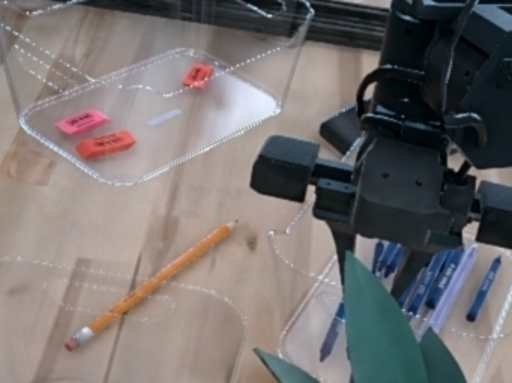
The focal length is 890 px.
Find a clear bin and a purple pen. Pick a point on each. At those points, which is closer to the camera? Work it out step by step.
Clear bin: pixel (134, 41), depth ~ 86.8 cm
Purple pen: pixel (443, 311), depth ~ 67.7 cm
Depths: 67.7 < 86.8
Closer: purple pen
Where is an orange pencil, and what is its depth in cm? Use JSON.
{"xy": [180, 263], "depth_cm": 67.6}
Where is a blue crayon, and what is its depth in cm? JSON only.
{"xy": [491, 271], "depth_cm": 72.5}
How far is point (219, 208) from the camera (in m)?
0.745
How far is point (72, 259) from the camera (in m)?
0.670
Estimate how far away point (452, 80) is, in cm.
47.3
